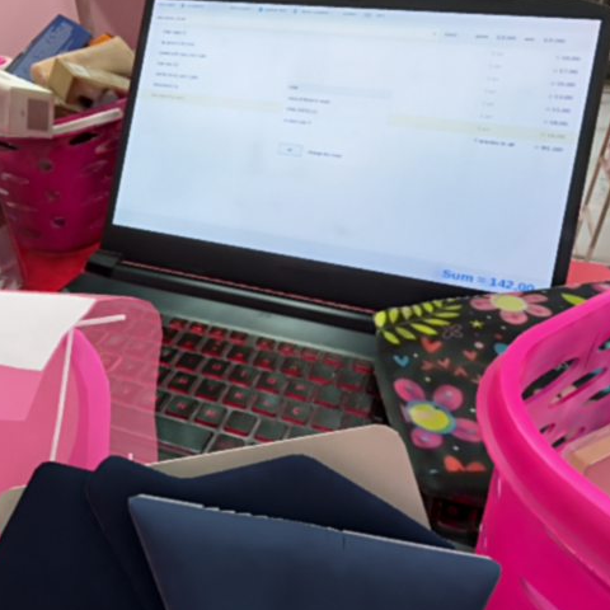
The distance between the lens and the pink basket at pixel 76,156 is 47.4 centimeters.
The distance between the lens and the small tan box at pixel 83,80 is 44.5 centimeters.
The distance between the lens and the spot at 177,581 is 8.3 centimeters.
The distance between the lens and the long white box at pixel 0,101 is 39.5 centimeters.
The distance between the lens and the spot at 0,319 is 9.3 centimeters.
